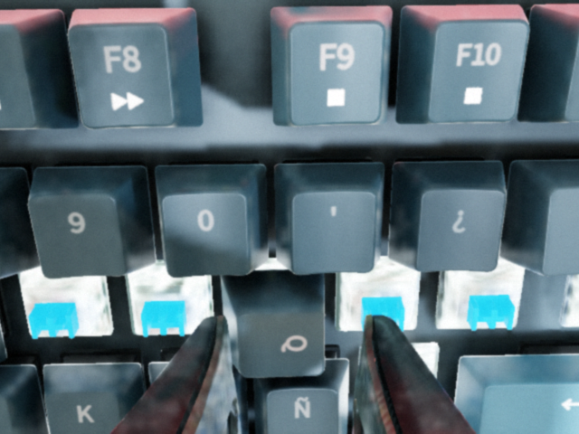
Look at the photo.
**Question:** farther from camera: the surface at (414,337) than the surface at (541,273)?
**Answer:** Yes

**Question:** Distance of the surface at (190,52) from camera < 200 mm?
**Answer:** Yes

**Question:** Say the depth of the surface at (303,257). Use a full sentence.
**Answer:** The depth at the surface at (303,257) is 106 mm.

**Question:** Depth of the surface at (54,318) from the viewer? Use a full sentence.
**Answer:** From the lens, the surface at (54,318) is about 119 mm away.

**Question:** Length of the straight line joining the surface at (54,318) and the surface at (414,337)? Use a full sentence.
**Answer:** The straight-line distance between the surface at (54,318) and the surface at (414,337) is 67 mm.

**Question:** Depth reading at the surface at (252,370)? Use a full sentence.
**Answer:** The camera is separated from the surface at (252,370) by 115 mm.

